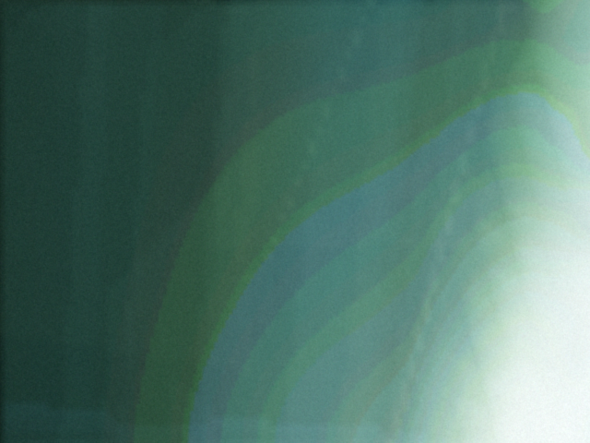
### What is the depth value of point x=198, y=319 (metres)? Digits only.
0.859

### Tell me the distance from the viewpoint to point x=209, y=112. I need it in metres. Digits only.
0.839

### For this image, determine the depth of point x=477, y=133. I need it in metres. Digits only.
0.850

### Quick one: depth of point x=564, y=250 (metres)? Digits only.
0.865

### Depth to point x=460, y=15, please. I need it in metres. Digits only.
0.838

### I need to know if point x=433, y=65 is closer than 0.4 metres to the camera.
No

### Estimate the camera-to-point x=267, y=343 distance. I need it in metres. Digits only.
0.864

